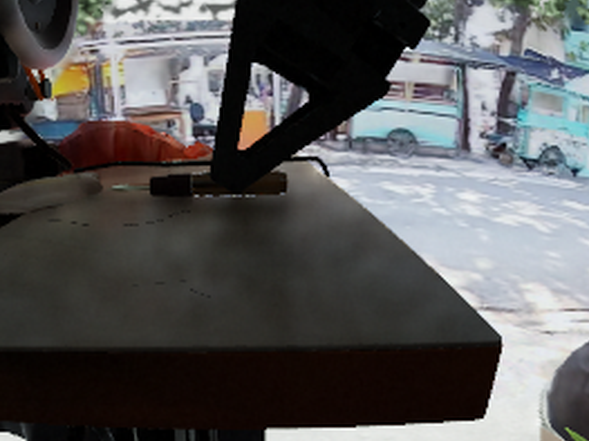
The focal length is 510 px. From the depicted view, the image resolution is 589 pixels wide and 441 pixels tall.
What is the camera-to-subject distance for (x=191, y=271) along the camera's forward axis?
0.131 meters

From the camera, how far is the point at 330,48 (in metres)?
0.186

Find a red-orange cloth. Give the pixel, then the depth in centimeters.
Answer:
[151,144], 36.3 centimeters

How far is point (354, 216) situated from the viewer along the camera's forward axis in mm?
203

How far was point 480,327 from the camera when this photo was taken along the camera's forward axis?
0.102m

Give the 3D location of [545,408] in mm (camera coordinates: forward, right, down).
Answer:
(1514, 887, 581)

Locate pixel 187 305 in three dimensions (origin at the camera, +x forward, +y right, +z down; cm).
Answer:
(10.9, -2.4, 1.9)

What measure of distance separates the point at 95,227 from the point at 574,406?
1.607 m

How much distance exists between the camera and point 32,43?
22.2 cm

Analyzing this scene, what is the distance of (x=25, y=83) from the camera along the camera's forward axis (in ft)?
1.035

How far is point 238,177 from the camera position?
0.693 ft

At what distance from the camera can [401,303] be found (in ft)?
0.375

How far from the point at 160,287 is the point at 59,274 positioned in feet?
0.109

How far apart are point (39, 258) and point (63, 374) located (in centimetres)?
6.8
